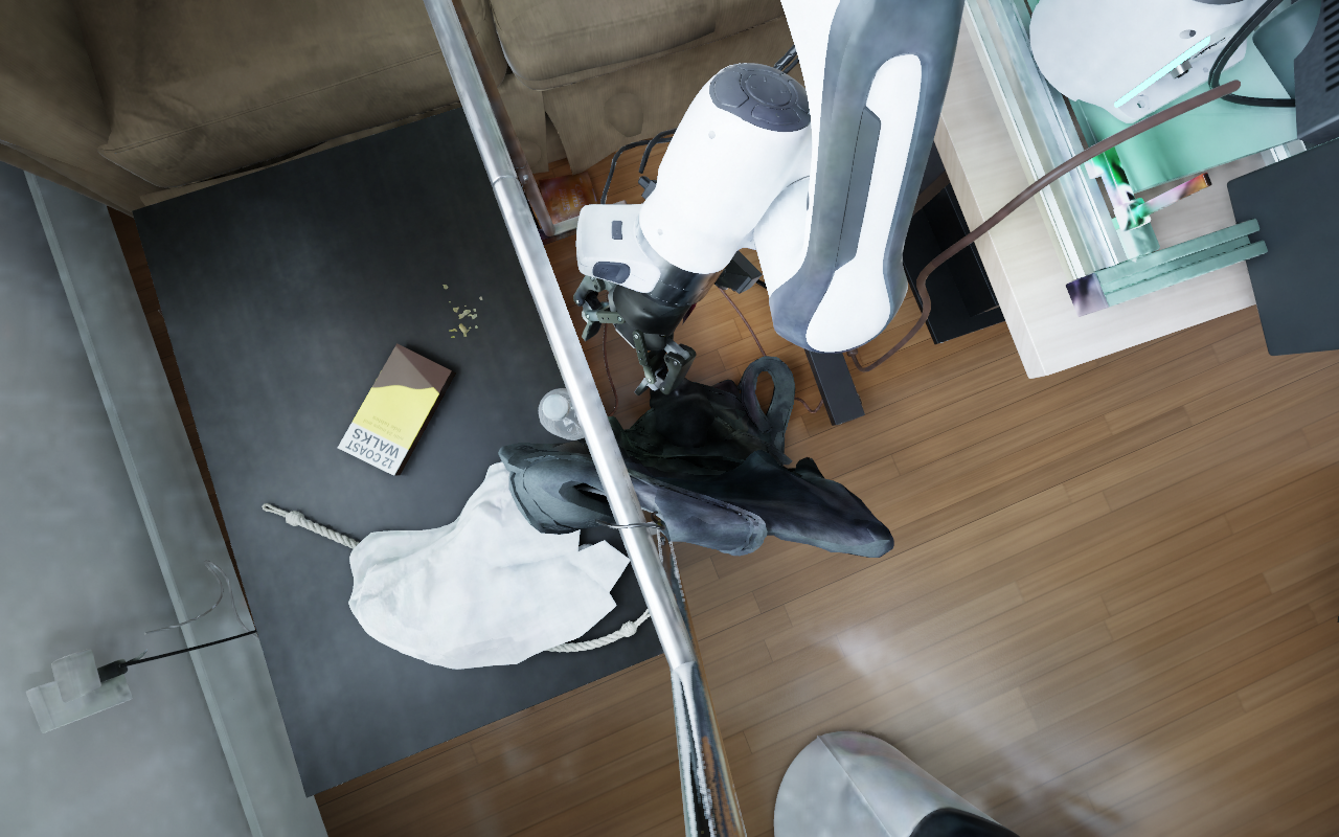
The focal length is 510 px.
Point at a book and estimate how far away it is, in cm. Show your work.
Pixel: (387, 437)
Edge pixels: (368, 462), (425, 357)
Size in the image = √((425 − 368)² + (462 − 357)²) = 119 px
True size ≈ 17.2 cm
Depth = focal length × true size / size in the image = 510 × 17.2 / 119 = 73.7 cm
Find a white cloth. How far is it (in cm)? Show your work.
Pixel: (414, 587)
Edge pixels: (454, 521), (530, 656)
Size in the image = √((530 − 454)² + (656 − 521)²) = 155 px
True size ≈ 22.1 cm
Depth = focal length × true size / size in the image = 510 × 22.1 / 155 = 72.7 cm
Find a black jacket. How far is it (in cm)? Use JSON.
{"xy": [699, 440], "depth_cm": 112.2}
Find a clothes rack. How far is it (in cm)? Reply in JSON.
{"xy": [477, 89], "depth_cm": 38.5}
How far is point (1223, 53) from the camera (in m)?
0.465
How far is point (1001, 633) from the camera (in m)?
1.245
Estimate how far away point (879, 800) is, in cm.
98.2
